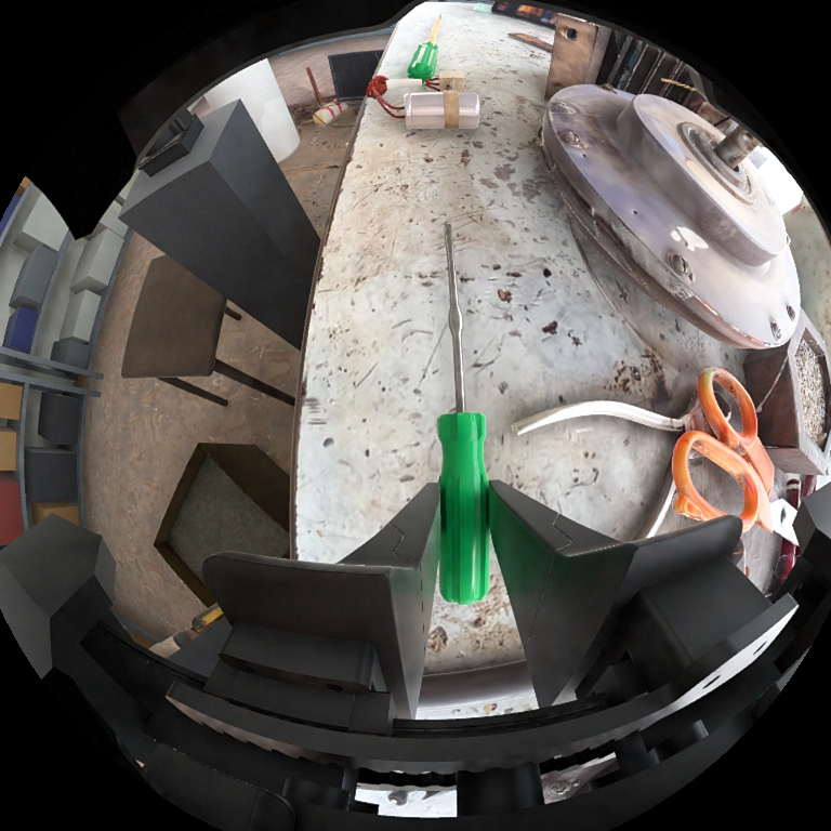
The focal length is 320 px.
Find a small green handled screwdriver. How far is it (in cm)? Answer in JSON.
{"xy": [460, 585], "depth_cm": 9.3}
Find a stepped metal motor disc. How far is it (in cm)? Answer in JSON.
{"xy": [681, 238], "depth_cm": 8.3}
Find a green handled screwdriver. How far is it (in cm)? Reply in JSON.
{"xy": [421, 58], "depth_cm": 14.3}
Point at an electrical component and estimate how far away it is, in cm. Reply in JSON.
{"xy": [464, 110], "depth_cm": 13.4}
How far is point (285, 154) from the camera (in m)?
1.130
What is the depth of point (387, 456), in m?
0.138
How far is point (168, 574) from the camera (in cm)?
99.1
